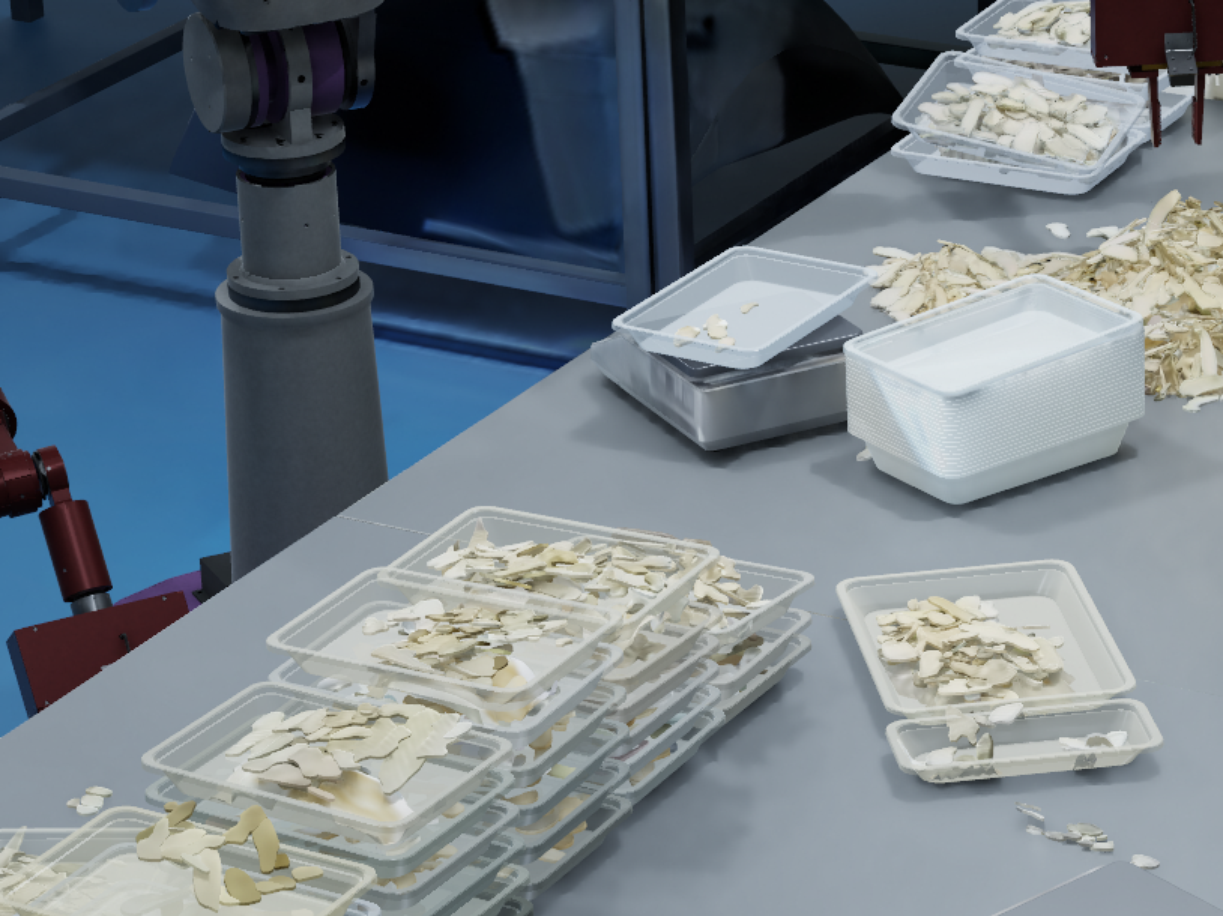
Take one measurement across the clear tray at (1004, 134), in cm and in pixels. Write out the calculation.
Actual span ≈ 23.8 cm
Opposite edges: (912, 90), (1122, 140)
Span in pixels = √((1122 - 912)² + (140 - 90)²) = 216 px
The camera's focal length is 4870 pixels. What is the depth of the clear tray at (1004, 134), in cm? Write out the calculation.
Depth = focal length · actual span / span in pixels = 4870 · 23.8 / 216 = 536.6 cm
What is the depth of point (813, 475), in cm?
445.1
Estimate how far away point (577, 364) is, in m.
4.715
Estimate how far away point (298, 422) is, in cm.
495.0
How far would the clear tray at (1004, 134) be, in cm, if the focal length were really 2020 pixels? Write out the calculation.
Depth = focal length · actual span / span in pixels = 2020 · 23.8 / 216 = 222.6 cm
